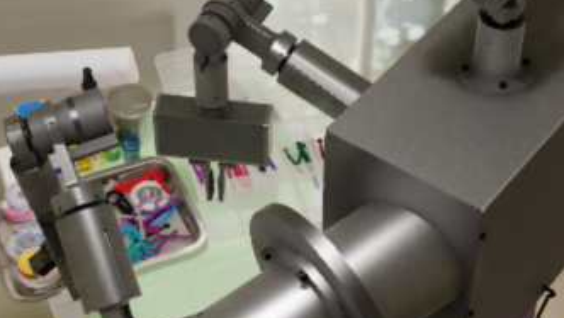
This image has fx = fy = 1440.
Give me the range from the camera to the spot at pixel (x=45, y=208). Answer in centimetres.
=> 173 cm
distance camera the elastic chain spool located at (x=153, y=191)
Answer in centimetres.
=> 222 cm
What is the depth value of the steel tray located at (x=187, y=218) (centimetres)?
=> 218 cm
